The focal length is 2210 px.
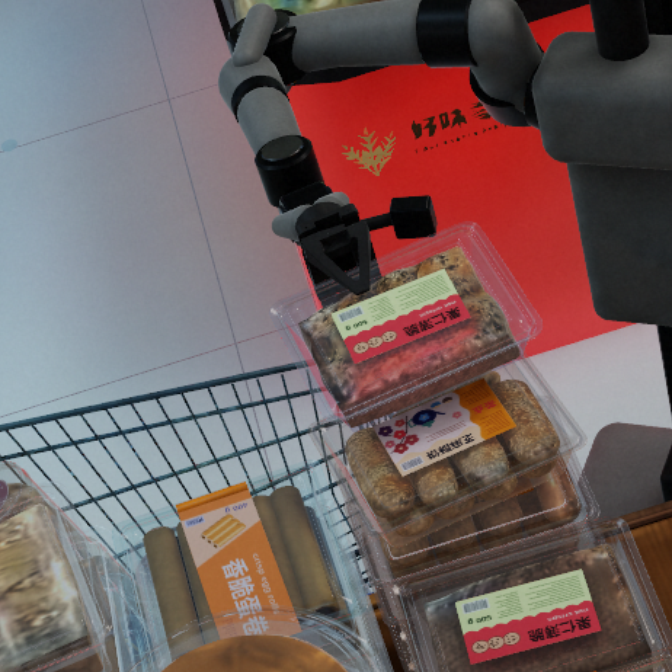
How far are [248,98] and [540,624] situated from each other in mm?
767

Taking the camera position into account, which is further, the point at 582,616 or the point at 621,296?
the point at 621,296

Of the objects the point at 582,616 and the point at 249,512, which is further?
the point at 249,512

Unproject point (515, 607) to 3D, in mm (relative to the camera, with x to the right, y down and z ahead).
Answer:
(162, 245, 1992)

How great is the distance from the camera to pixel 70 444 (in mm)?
2805

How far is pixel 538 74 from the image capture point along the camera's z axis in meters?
2.536

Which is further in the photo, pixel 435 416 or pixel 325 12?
pixel 325 12

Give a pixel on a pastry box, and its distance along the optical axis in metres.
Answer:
[469, 537], 2.075 metres

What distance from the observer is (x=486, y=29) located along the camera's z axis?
8.140 feet

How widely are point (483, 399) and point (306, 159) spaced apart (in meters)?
0.364

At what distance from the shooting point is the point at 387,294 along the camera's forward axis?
2145mm

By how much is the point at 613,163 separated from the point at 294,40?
396 mm

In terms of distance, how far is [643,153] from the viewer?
253.4 centimetres

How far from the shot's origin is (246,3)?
3.351 m

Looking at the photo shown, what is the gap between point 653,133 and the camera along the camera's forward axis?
8.224 feet

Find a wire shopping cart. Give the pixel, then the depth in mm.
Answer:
(125,489), 2878 mm

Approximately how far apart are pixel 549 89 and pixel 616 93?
7.9 centimetres

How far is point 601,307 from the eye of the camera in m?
2.782

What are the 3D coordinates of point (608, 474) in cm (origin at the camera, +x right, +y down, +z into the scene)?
(40.6, 20.7, 329.4)
